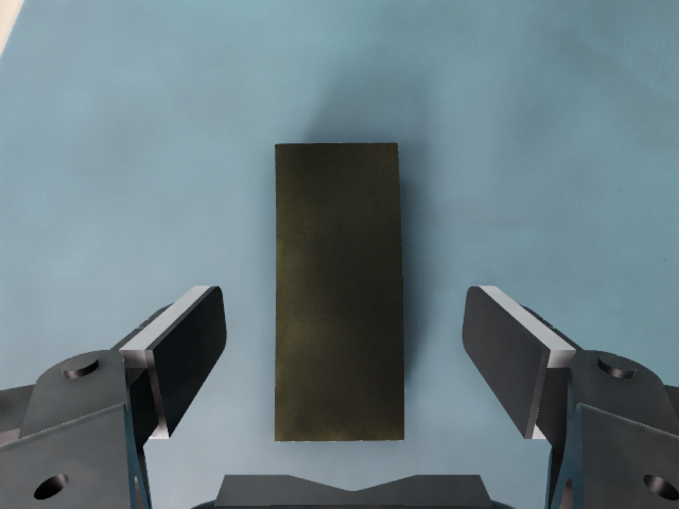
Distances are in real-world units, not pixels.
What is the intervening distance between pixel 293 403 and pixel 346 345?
0.028 metres

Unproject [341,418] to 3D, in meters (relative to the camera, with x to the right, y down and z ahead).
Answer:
(0.001, 0.059, 0.115)

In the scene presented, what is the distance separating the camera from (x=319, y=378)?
116mm

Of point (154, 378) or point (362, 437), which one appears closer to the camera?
point (154, 378)

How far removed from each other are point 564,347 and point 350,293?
6.9 centimetres

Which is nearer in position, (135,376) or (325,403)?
(135,376)

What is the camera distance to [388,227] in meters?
0.120

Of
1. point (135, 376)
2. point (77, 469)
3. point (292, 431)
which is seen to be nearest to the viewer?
point (77, 469)

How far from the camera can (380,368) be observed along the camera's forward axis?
11.6 cm

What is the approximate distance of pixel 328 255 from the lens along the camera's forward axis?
0.391 ft

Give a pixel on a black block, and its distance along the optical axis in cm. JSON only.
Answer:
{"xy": [355, 371], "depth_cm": 11.6}

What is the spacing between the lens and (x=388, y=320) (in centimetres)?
11.8

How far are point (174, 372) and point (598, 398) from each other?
8.0 centimetres

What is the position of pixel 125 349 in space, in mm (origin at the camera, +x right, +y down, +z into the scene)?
(-42, 19, 63)

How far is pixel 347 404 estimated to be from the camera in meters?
0.115

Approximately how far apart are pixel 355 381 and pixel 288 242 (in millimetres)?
57

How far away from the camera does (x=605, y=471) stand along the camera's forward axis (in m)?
0.032

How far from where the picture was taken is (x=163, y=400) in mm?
67
